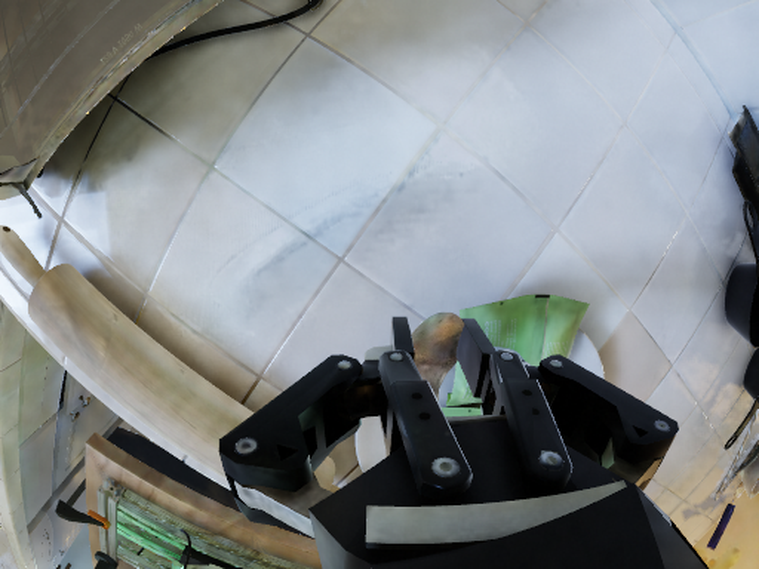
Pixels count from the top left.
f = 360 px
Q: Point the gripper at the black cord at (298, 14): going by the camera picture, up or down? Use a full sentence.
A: In this camera frame, the fingers aim at the black cord at (298, 14) once they move up.
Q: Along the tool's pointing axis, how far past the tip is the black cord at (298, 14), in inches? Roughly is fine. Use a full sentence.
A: The remaining forward travel before the fingers are even with the black cord at (298, 14) is 3 inches.
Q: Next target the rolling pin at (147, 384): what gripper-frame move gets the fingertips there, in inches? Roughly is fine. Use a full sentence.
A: Getting the fingertips onto the rolling pin at (147, 384) requires moving 7 inches to the left, 2 inches down and 1 inch forward.
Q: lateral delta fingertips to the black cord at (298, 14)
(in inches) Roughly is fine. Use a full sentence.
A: To line the gripper up with the black cord at (298, 14), it needs to move 3 inches to the left.
